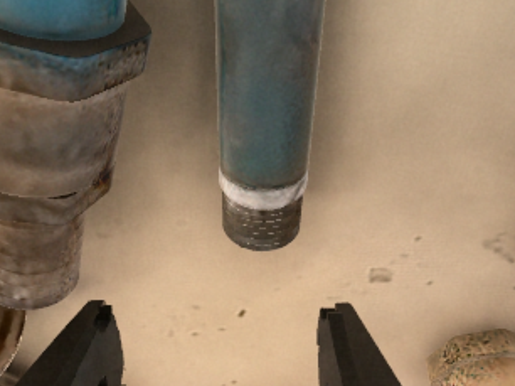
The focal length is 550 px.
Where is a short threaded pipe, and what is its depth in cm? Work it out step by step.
Pixel: (276, 112)
Endpoints: (217, 77), (317, 77)
Apparent span = 317 - 217 = 100 px
Physical span ≈ 2.0 cm
Distance from the camera = focal length × physical span / apparent span = 550 × 2.0 / 100 = 11.0 cm
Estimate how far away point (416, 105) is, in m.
0.131
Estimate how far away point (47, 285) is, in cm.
12.9
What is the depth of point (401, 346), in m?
0.192
